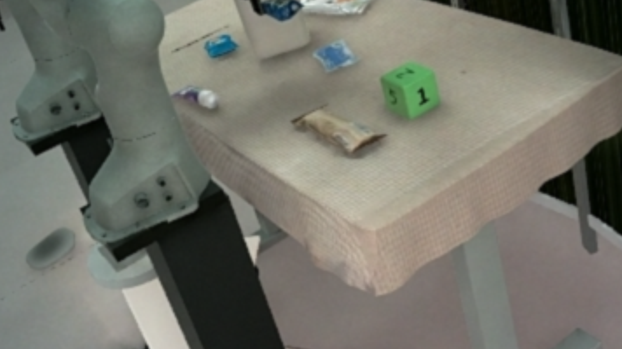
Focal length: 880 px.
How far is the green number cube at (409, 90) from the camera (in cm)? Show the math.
Real size ≈ 10.2 cm
Endpoints: (386, 102), (434, 78)
Apparent size = √((434 − 386)² + (102 − 78)²) = 54 px
Depth = focal length × real size / apparent size = 880 × 10.2 / 54 = 166.2 cm
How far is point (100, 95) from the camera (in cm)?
137.9
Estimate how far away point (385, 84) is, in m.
1.588
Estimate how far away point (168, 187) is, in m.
1.443
